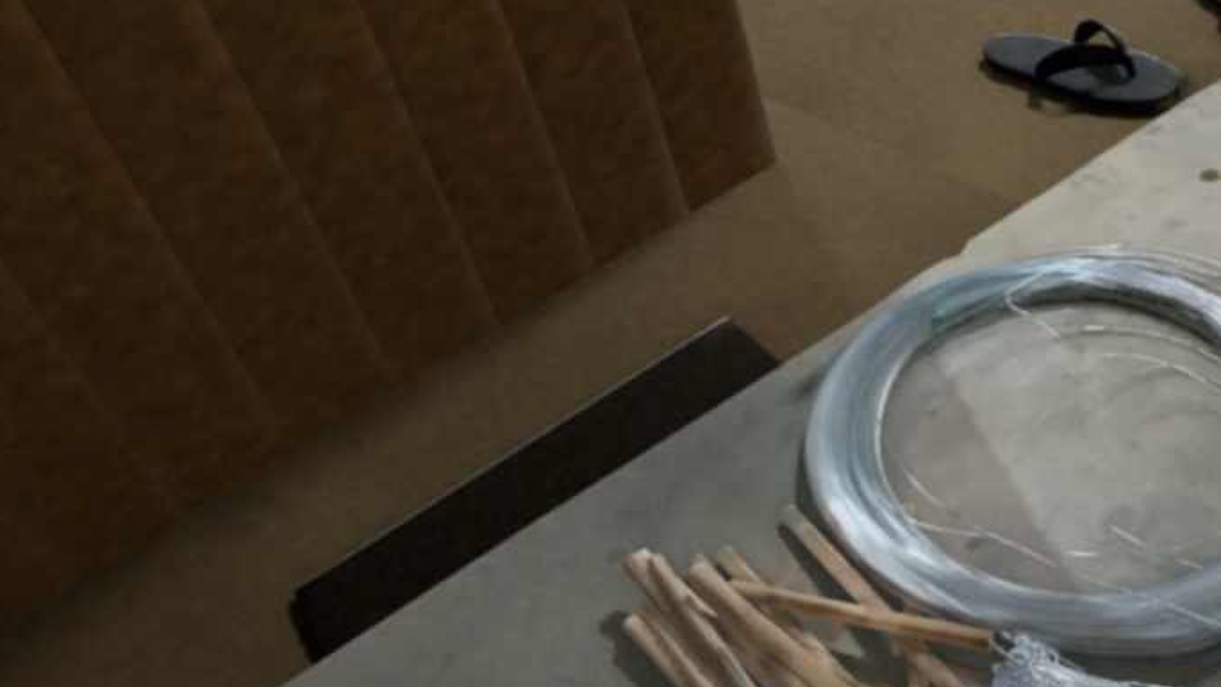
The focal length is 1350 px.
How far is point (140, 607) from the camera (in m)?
1.431
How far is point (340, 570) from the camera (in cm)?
138.2
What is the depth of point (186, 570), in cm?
145.7
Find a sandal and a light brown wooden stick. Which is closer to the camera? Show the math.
Sandal: at (1105, 72), depth ≈ 169.2 cm
Light brown wooden stick: at (738, 605), depth ≈ 97.5 cm
Depths: 97.5 < 169.2
Answer: light brown wooden stick
